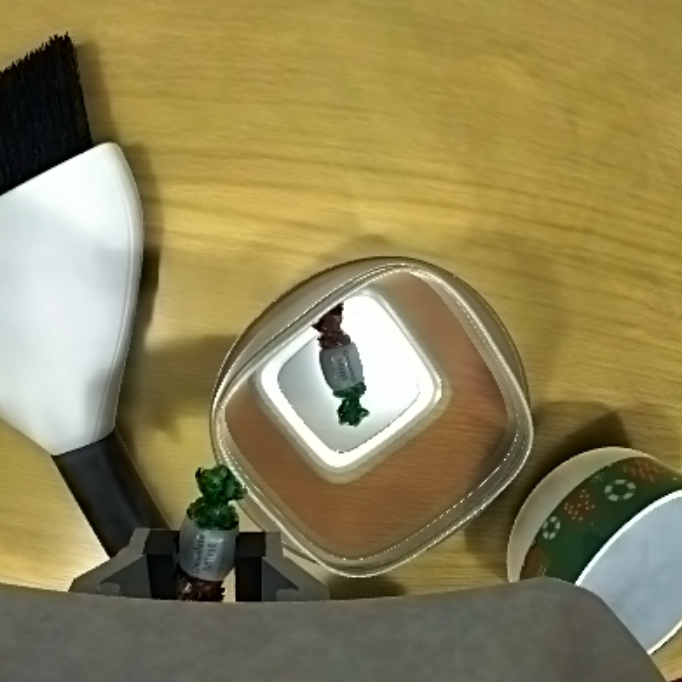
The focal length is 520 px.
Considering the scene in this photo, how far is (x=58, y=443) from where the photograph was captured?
21.6 cm

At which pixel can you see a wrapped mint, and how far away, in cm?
(208, 525), 14.5 cm

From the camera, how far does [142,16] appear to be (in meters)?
0.208

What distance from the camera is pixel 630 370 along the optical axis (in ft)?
0.954

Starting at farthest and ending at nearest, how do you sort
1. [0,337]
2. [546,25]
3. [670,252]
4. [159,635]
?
[670,252] → [546,25] → [0,337] → [159,635]

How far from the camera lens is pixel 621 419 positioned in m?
0.297

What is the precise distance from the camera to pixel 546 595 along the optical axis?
0.364 feet

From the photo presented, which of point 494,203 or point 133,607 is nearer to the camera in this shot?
point 133,607

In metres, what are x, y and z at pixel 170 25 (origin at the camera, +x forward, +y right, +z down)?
(0.211, -0.078, -0.155)

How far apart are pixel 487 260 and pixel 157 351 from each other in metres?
0.173

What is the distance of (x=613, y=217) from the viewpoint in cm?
27.0

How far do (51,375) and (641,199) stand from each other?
0.336 m

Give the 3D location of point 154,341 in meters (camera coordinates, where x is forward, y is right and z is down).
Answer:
(0.240, -0.090, 0.000)

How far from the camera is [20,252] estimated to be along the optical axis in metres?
0.197

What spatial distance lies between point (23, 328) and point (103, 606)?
6.21 inches

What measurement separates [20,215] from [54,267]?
2.9cm

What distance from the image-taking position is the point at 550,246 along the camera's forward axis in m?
0.266

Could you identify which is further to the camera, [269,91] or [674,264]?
[674,264]
